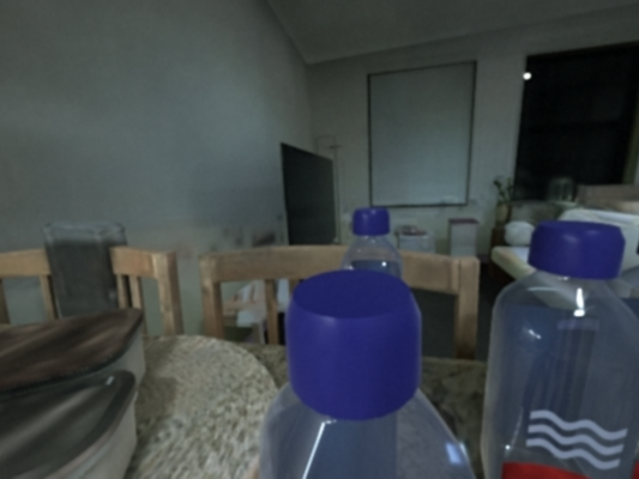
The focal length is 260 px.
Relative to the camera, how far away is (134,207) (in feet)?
3.573

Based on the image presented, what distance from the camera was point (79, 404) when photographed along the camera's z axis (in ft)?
0.646

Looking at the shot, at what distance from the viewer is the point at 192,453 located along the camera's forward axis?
212mm

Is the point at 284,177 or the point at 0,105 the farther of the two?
the point at 284,177

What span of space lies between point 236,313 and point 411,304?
1.533m

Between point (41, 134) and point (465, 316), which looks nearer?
point (465, 316)

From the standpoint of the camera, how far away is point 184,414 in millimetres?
249

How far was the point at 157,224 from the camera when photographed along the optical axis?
1.191 meters

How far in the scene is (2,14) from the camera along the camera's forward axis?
0.738 metres

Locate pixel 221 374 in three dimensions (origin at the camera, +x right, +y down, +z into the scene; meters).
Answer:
(-0.108, 0.152, 0.299)

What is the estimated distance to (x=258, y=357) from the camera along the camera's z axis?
32.9cm

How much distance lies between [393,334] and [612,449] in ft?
0.523

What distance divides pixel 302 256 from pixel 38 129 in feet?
3.019

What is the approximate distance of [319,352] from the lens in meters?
0.055

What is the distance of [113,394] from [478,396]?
1.023 ft

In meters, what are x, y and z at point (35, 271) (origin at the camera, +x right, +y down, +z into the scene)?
(-0.618, 0.070, 0.610)

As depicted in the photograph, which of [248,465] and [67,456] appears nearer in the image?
[67,456]

